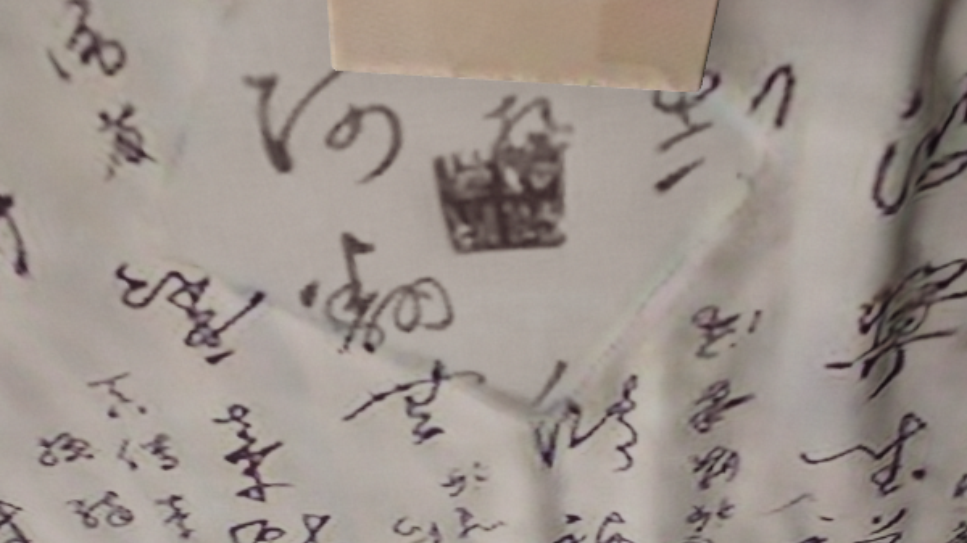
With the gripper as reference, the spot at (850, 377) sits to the right.
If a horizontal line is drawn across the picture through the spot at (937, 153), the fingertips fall below it.
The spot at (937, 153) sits 166 millimetres from the gripper's fingertips.
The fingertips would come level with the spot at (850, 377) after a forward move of 108 millimetres.
